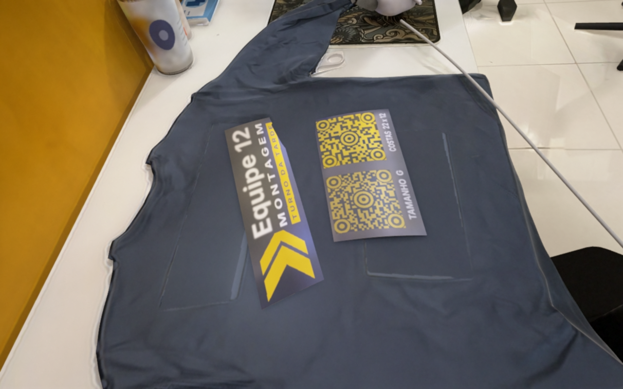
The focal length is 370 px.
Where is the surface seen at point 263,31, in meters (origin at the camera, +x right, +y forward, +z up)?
(-0.101, 0.778, 0.343)

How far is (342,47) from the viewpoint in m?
0.733

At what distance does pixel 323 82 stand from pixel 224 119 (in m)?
0.187

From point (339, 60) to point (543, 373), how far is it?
1.901ft

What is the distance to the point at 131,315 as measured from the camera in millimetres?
451

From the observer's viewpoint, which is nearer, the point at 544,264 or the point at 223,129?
the point at 544,264

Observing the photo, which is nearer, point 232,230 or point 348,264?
point 348,264

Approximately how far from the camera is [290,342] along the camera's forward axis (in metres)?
0.415

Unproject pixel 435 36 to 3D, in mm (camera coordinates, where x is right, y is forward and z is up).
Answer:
(242, 722, 309)

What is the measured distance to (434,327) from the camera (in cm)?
41.0

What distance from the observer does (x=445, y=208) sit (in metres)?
0.494

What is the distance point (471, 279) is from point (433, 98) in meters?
0.315

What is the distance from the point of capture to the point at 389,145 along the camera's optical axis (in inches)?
22.09

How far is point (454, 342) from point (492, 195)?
0.208 metres

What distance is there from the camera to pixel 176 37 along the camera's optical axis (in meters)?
0.686

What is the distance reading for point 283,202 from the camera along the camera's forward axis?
0.520m

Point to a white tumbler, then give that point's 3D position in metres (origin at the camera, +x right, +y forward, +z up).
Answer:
(155, 19), at (-0.271, 0.639, 0.304)

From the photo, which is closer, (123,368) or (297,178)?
(123,368)
